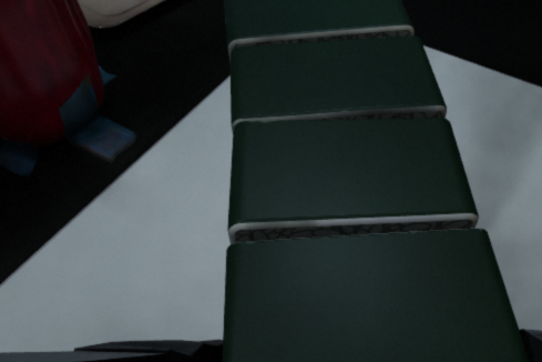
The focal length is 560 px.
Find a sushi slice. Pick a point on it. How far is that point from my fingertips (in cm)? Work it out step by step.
Where the fingertips would meet: pixel (358, 355), depth ≈ 9.3 cm
Sushi slice: pixel (360, 333), depth ≈ 6.8 cm
Forward = object depth - fingertip depth = 6.8 - 9.3 = -2.5 cm
Right of the fingertips ≈ -0.1 cm
Down from the fingertips ≈ -1.0 cm
Straight-line distance = √(forward² + right² + down²) = √((-2.5)² + (-0.1)² + (-1.0)²) = 2.7 cm
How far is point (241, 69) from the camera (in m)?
0.101
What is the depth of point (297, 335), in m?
0.068
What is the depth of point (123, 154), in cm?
31.5
